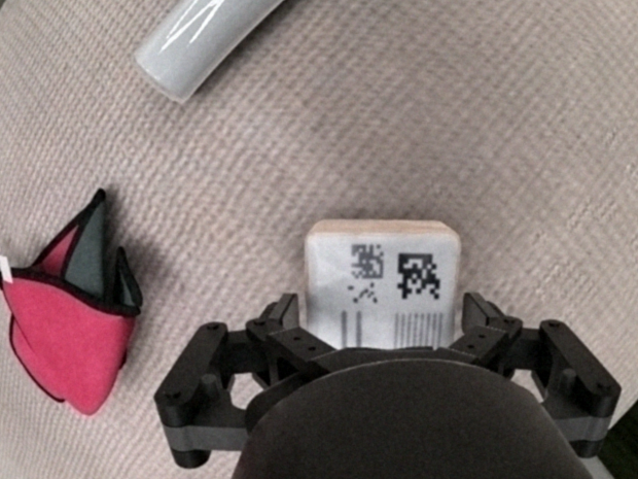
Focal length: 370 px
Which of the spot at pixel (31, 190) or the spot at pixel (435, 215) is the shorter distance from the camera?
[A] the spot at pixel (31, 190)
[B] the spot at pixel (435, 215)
B
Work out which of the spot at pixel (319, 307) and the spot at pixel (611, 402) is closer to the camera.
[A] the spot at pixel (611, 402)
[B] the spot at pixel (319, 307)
A
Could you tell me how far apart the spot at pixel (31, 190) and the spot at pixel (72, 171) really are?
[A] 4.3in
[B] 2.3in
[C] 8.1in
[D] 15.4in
B
